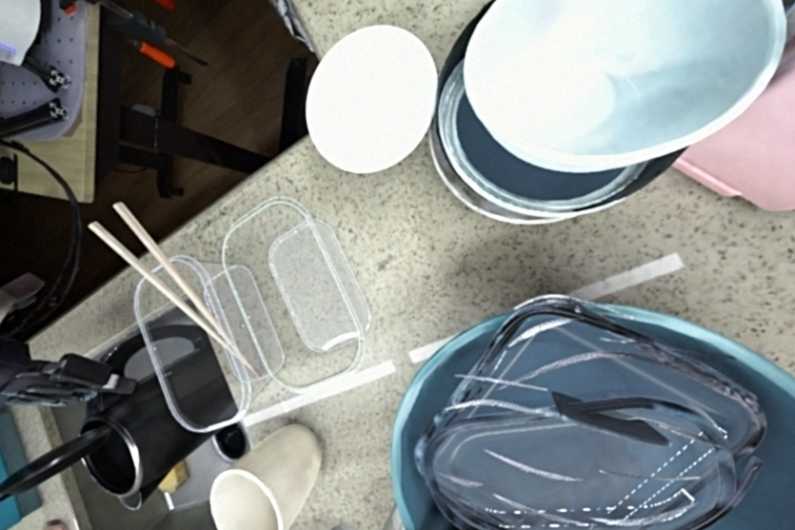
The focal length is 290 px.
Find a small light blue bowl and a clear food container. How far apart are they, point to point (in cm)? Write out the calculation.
Small light blue bowl: at (666, 44), depth ≈ 18.5 cm
Clear food container: at (309, 300), depth ≈ 35.6 cm
Gap in the image plane ≈ 34.0 cm
Depth gap = 35.6 − 18.5 = 17.1 cm
Distance = √(gap in the image plane² + depth gap²) = √(34.0² + 17.1²) = 38.1 cm
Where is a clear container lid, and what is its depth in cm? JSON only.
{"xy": [656, 479], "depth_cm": 16.8}
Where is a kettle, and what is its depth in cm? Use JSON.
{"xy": [137, 434], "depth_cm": 38.4}
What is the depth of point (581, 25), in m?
0.21
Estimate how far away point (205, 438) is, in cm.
46.9
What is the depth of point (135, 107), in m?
1.63
